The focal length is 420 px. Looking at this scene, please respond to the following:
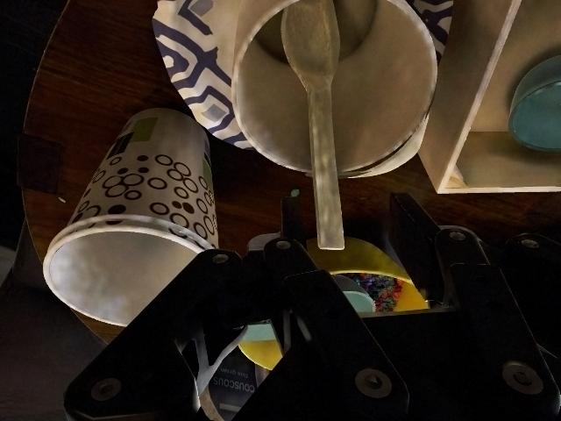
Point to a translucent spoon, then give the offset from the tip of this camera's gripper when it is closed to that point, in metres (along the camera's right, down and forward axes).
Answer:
(321, 37), offset (-0.004, -0.092, 0.049)

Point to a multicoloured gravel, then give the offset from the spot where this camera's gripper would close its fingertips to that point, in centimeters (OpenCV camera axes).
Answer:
(387, 282), offset (7.1, 6.4, 21.0)

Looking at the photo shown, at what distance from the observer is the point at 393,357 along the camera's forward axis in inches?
3.32

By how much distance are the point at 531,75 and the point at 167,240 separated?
0.820ft

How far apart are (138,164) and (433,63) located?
0.495 feet

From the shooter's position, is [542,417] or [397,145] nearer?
[542,417]

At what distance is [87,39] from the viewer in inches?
9.53

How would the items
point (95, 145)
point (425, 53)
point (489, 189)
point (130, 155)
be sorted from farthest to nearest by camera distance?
1. point (95, 145)
2. point (489, 189)
3. point (130, 155)
4. point (425, 53)

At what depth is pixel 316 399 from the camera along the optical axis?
0.246 feet

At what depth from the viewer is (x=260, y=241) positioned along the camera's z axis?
0.136 metres

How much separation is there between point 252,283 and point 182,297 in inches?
0.86

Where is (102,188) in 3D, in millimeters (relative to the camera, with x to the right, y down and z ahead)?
(-89, -11, 209)

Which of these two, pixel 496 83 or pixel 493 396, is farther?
pixel 496 83

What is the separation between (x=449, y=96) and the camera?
0.241 metres

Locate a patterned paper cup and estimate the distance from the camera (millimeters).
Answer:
[147, 176], 214 millimeters

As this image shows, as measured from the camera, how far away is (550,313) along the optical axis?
0.121 m

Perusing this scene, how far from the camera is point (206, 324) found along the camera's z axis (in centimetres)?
12.5

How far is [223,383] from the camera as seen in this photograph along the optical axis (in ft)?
1.402

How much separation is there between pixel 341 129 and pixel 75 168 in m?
0.206

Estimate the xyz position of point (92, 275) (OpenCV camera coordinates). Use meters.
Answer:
(-0.107, 0.037, 0.238)
